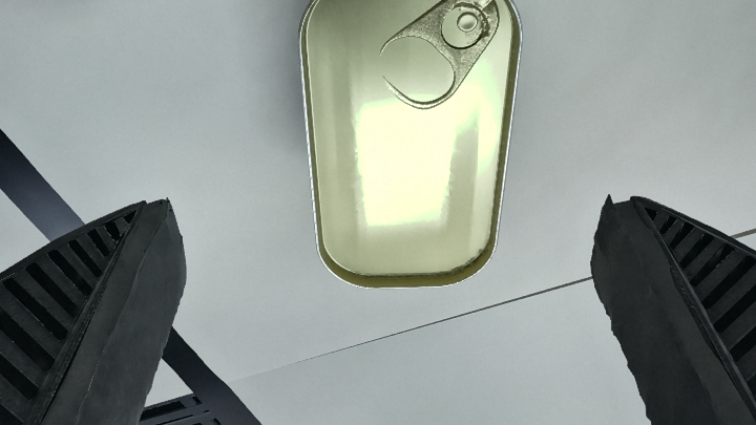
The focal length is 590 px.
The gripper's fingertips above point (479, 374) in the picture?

yes

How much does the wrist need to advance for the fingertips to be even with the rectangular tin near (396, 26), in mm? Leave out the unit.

40

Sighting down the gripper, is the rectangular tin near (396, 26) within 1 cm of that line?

no

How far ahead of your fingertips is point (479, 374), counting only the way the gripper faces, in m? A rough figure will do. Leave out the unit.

0.08

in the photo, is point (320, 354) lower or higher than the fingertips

lower

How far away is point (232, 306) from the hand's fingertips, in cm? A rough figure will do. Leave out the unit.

15

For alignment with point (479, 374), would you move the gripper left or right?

right

